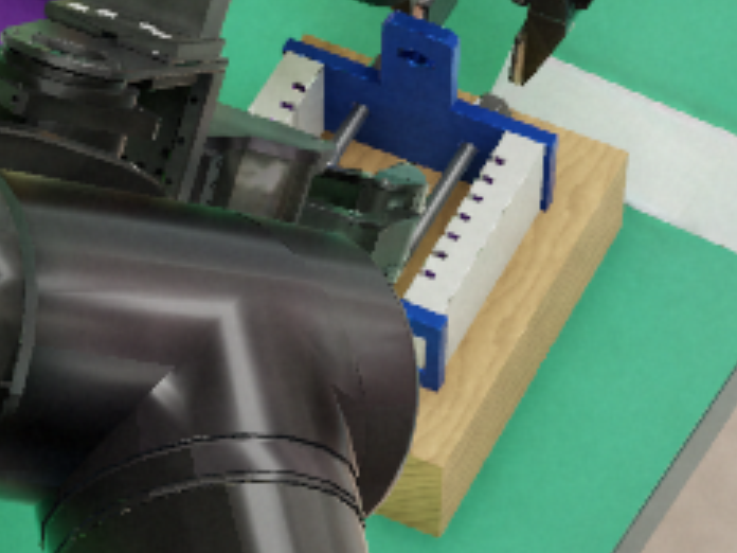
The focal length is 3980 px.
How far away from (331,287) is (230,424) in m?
0.055

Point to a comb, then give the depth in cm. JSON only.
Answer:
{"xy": [490, 214], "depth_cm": 130.7}

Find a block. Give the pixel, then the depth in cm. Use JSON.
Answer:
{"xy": [513, 360], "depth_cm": 132.1}

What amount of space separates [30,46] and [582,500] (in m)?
0.382

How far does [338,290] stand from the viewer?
949 millimetres

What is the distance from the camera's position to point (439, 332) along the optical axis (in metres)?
1.278

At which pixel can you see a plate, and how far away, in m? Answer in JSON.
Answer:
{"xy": [405, 93], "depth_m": 1.340}

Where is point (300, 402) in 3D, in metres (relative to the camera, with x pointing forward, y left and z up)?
(0.923, 0.016, -0.029)

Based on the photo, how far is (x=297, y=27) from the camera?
4.789 feet

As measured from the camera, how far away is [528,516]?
132.2 centimetres

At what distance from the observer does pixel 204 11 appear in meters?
1.058

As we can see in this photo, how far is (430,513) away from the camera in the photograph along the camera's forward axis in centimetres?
130.7

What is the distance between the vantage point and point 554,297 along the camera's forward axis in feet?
4.410

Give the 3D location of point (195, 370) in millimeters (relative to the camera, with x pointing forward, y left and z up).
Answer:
(915, 40, -22)

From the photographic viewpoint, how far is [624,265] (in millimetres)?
1391
